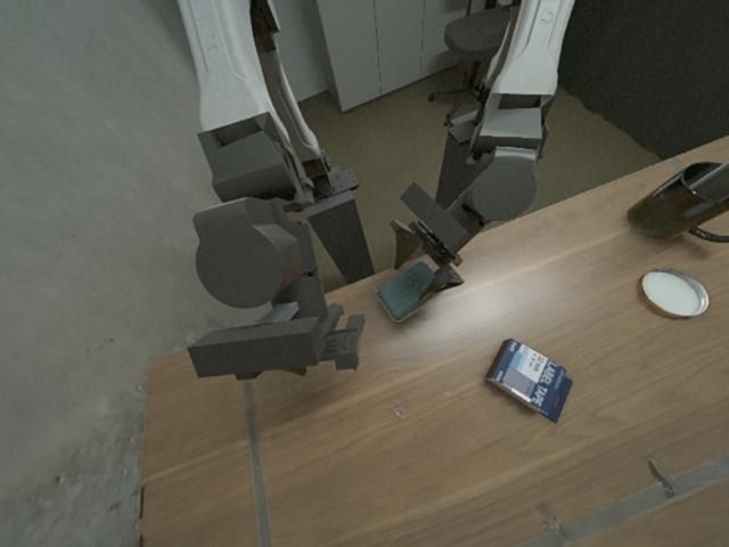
The distance from the camera to the white jar lid located at column 657, row 295 is 407 mm.
The z-distance from the camera to the black cup located at column 655, row 214 is 421 mm.
The distance from the camera to the label tape box located at column 541, row 383 is 354 mm.
Measured from the camera, the closer of the surface at column 722, row 491 and the surface at column 515, row 97 is the surface at column 515, row 97.
From the viewpoint of this photo, the surface at column 411, row 365 is 426 mm away.
From the camera's viewpoint, the farther of the surface at column 646, row 406 and the surface at column 505, row 51 is the surface at column 505, row 51.
The estimated depth of the surface at column 57, row 334 from the camera is 388 mm.
